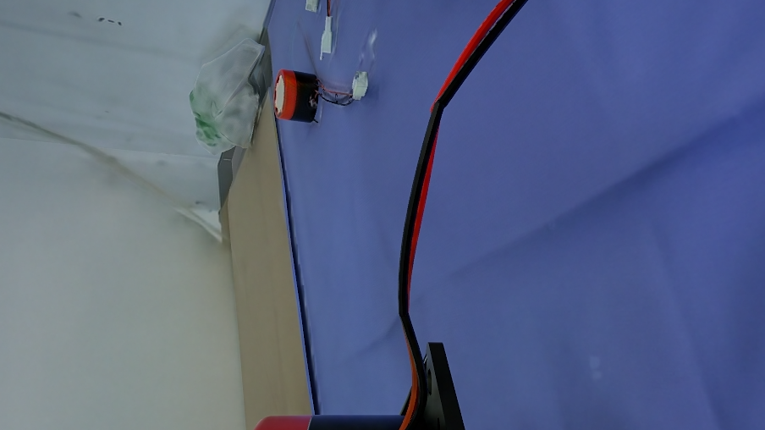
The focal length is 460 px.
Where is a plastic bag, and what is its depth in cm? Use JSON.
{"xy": [216, 85], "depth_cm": 69.8}
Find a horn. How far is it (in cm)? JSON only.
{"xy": [299, 108], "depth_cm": 50.6}
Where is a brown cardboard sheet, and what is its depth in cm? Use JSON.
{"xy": [285, 356], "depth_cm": 62.5}
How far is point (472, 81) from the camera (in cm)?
27.6
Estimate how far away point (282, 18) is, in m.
0.638
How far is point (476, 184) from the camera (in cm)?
27.5
